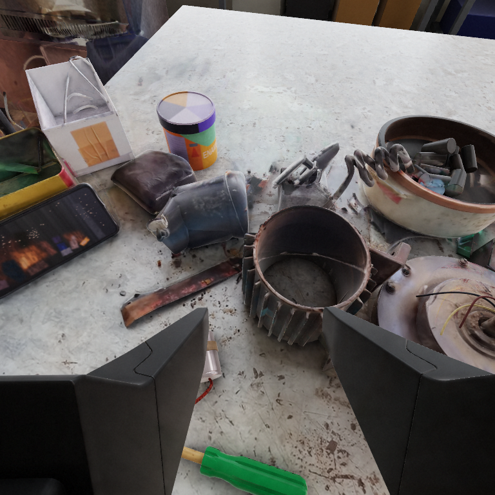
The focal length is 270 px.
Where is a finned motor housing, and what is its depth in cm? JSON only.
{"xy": [351, 267], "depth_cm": 31.4}
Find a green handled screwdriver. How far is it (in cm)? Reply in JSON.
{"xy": [247, 475], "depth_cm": 24.4}
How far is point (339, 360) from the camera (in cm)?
9.2
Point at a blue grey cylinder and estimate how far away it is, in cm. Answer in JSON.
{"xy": [209, 212], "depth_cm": 36.2}
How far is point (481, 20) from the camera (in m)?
1.32
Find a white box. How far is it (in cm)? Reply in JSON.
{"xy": [64, 87], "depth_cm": 46.9}
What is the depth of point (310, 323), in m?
0.27
